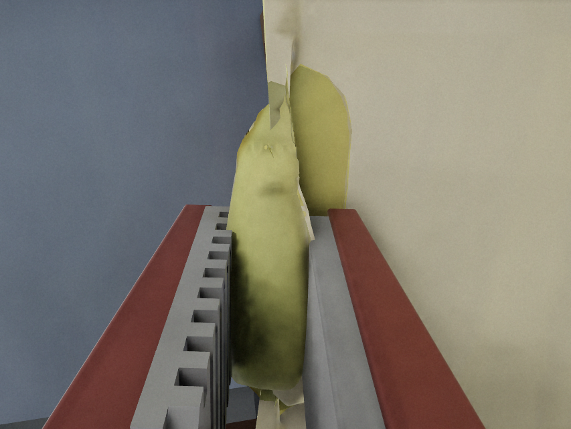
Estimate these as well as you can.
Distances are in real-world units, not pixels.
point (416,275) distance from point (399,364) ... 4.9 cm
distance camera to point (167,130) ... 132.6 cm
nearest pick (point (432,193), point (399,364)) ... Point (399,364)
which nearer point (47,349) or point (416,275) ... Point (416,275)
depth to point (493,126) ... 8.3 cm
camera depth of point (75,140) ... 126.2 cm
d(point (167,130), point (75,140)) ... 21.4 cm
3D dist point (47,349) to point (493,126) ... 128.0 cm
